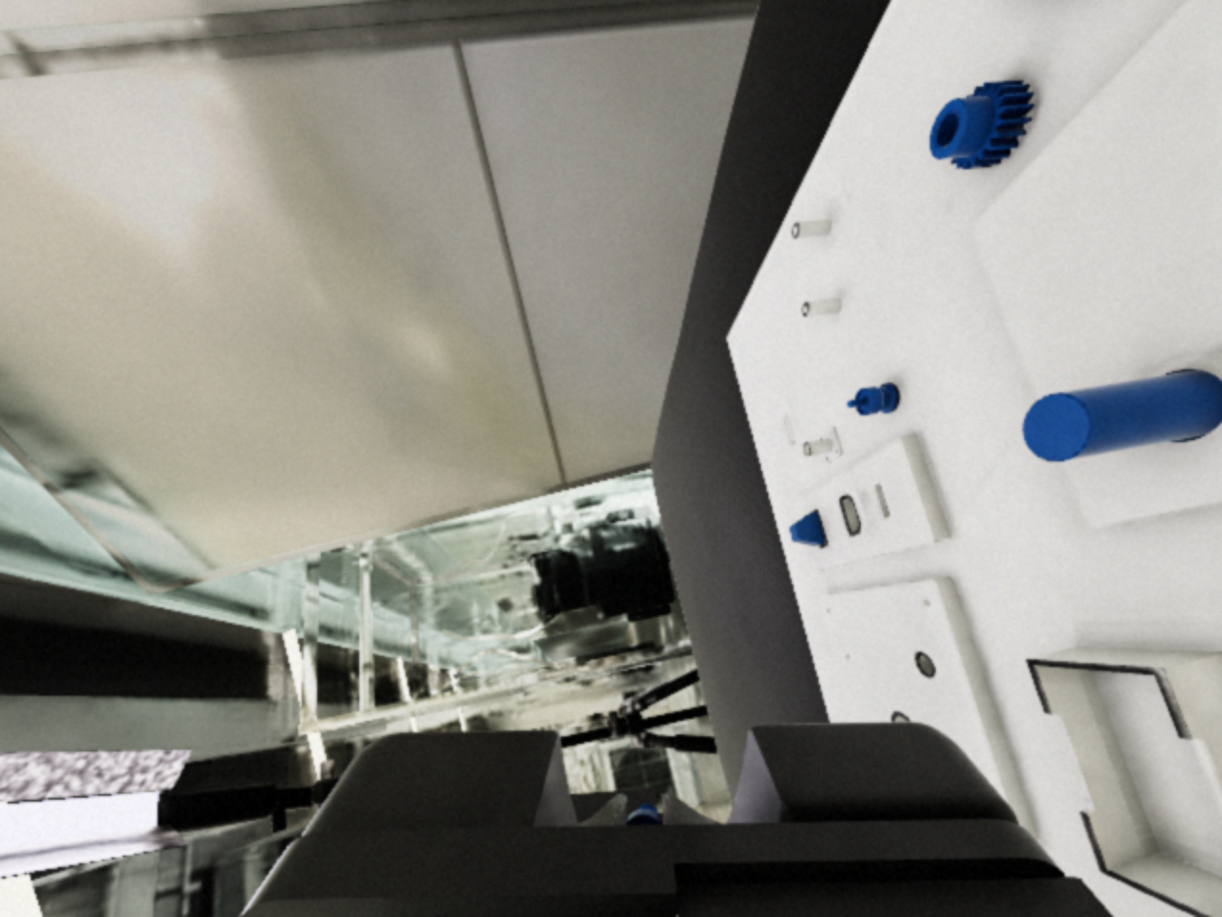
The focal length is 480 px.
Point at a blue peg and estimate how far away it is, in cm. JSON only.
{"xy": [1128, 404], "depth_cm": 10.4}
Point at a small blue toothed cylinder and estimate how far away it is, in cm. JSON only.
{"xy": [957, 137], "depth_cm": 15.1}
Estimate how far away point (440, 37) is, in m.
0.766
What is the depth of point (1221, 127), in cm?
10.1
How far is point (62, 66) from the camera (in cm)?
68.9
